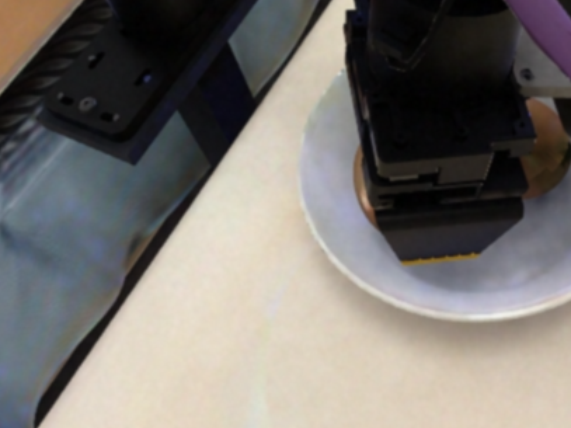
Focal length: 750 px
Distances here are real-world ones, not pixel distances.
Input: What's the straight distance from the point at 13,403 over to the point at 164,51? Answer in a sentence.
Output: I get 0.342 m.
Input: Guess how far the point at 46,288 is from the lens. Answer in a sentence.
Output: That's 0.659 m.
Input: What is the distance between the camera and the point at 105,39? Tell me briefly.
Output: 0.514 m, roughly.
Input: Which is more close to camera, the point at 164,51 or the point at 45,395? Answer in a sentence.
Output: The point at 164,51 is the nearer one.
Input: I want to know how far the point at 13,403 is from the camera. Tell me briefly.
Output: Approximately 0.654 m.
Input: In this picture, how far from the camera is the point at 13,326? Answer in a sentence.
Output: The camera is 0.646 m from the point at 13,326.
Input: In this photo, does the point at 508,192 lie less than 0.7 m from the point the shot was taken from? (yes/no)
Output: Yes.
